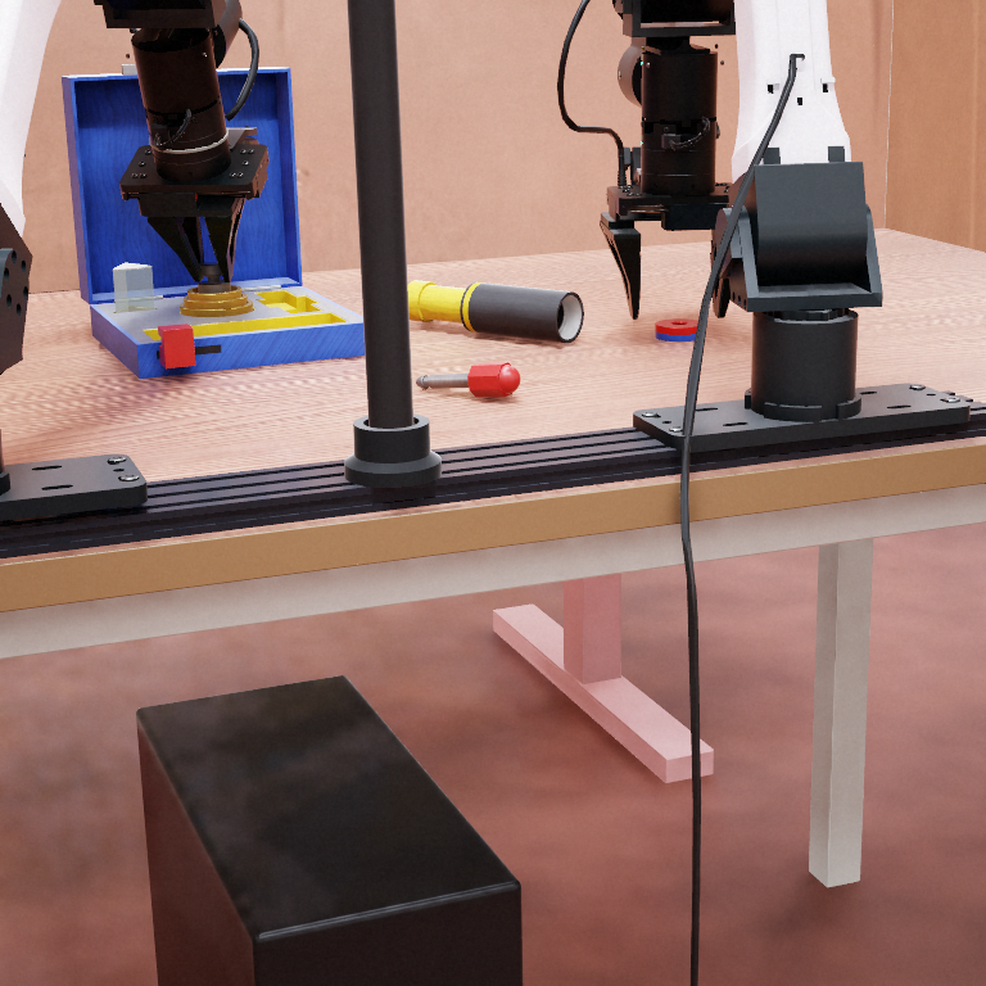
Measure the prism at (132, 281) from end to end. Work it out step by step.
Real span ≈ 3.8 cm
Endpoints: (131, 263), (135, 311)
Span in pixels = √((135 − 131)² + (311 − 263)²) = 48 px
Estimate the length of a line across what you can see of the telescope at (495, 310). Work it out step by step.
Real span ≈ 4.0 cm
Endpoints: (493, 334), (498, 283)
Span in pixels = √((498 − 493)² + (334 − 283)²) = 51 px
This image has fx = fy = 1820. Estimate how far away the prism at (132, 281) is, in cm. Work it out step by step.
Distance from the camera = focal length × real span / span in pixels = 1820 × 3.8 / 48 = 144.1 cm
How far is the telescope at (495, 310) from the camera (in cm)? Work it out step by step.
Distance from the camera = focal length × real span / span in pixels = 1820 × 4.0 / 51 = 142.7 cm
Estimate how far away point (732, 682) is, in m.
2.68
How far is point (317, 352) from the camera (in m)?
1.37
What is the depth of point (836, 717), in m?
2.02
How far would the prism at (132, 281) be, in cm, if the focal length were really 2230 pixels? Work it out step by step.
Distance from the camera = focal length × real span / span in pixels = 2230 × 3.8 / 48 = 176.5 cm
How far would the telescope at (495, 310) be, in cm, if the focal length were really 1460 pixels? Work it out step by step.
Distance from the camera = focal length × real span / span in pixels = 1460 × 4.0 / 51 = 114.5 cm
